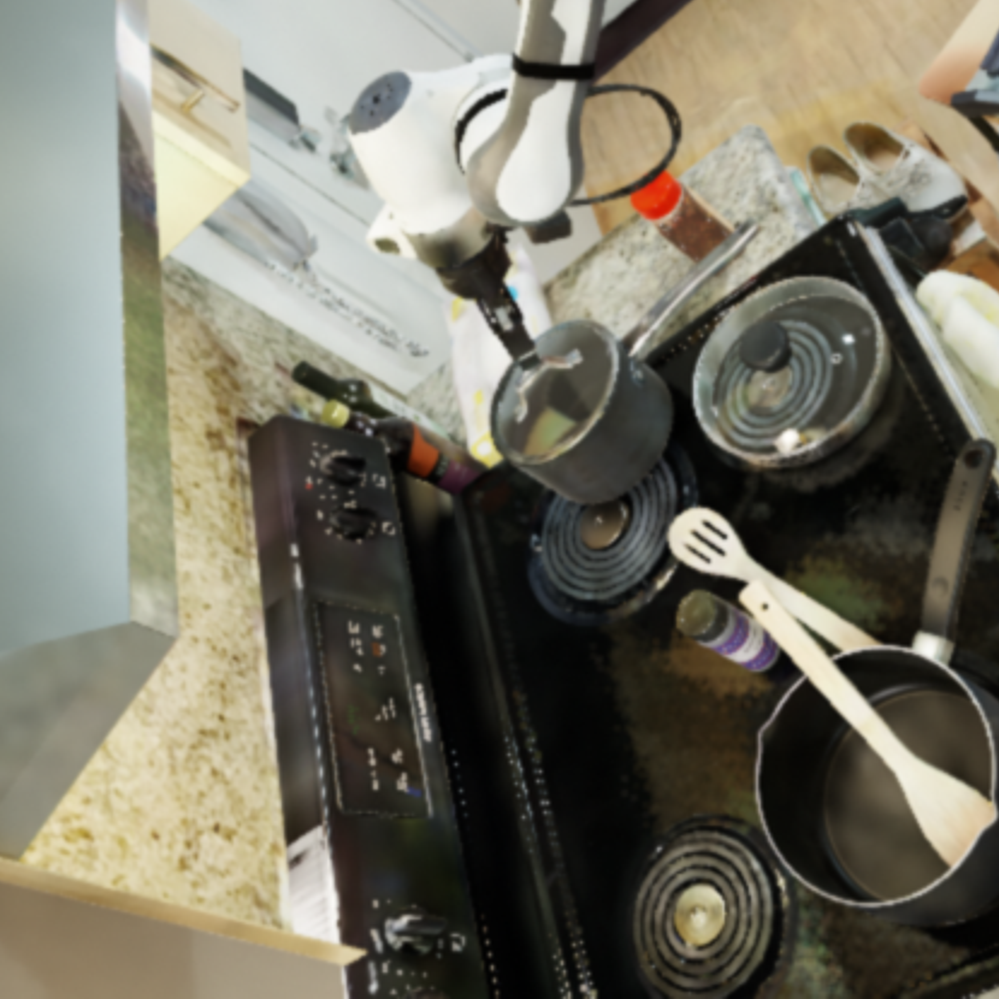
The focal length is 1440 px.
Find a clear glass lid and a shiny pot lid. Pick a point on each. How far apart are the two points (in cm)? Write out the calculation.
Clear glass lid: at (771, 395), depth ~ 142.7 cm
Shiny pot lid: at (530, 410), depth ~ 154.4 cm
Gap across the image ~ 22.9 cm
Depth gap = 154.4 - 142.7 = 11.7 cm
Straight-line distance = sqrt(gap across the image**2 + depth gap**2) = sqrt(22.9**2 + 11.7**2) = 25.7 cm
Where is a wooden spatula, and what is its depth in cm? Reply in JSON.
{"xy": [942, 805], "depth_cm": 113.7}
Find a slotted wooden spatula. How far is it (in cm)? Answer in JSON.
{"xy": [848, 631], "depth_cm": 131.2}
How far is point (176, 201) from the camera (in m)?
1.390
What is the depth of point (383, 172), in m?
1.285
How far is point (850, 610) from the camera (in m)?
1.331
